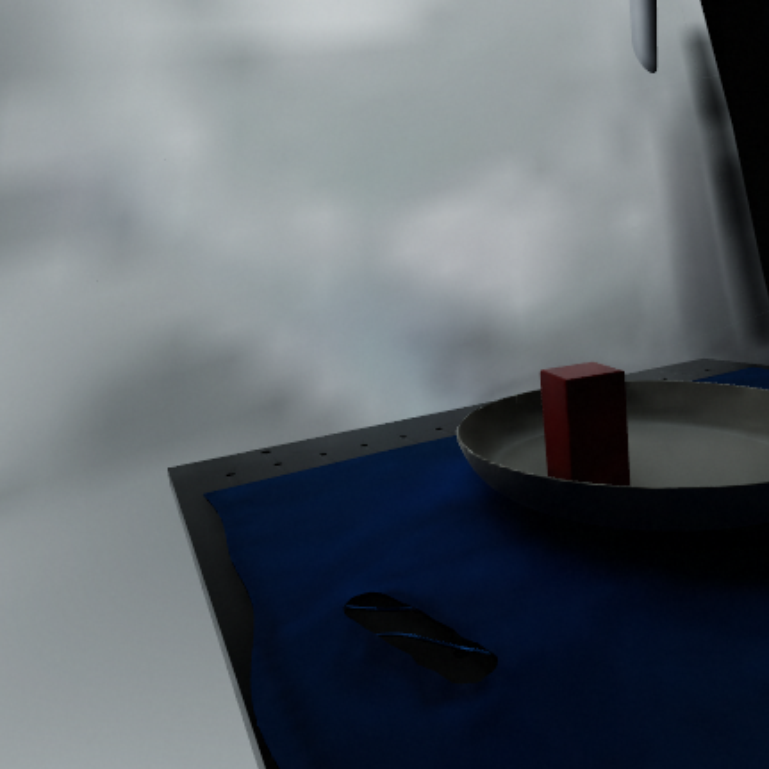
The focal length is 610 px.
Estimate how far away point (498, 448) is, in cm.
35.4
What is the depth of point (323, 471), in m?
0.357
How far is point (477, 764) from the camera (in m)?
0.140
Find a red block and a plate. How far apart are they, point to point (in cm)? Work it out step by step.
Red block: pixel (596, 457), depth: about 27.0 cm
Plate: pixel (694, 473), depth: about 30.0 cm
Gap in the image plane: about 5.7 cm
Depth gap = 30.0 - 27.0 = 3.0 cm
Straight-line distance = sqrt(gap in the image plane^2 + depth gap^2) = sqrt(5.7^2 + 3.0^2) = 6.4 cm
